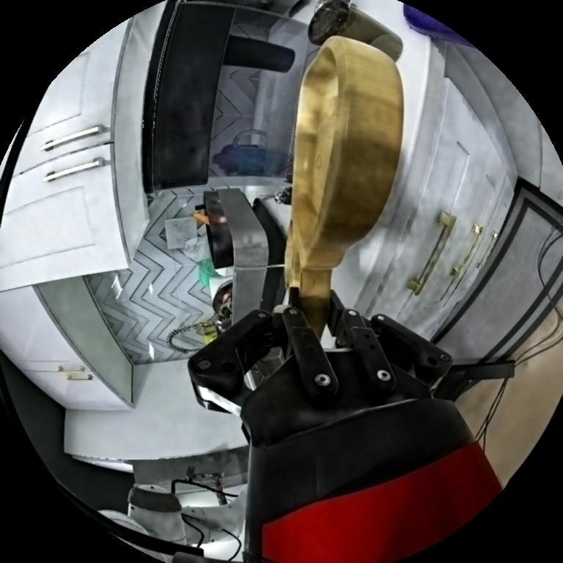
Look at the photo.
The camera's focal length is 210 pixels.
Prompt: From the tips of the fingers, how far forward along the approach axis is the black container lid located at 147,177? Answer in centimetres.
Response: 7.2 cm

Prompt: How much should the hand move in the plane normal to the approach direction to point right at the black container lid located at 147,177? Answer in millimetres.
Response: left by 176 mm; up by 118 mm

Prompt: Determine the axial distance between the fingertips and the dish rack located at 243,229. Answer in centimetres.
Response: 23.0 cm

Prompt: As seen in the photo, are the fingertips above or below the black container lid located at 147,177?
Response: below

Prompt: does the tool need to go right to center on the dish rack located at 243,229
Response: nope

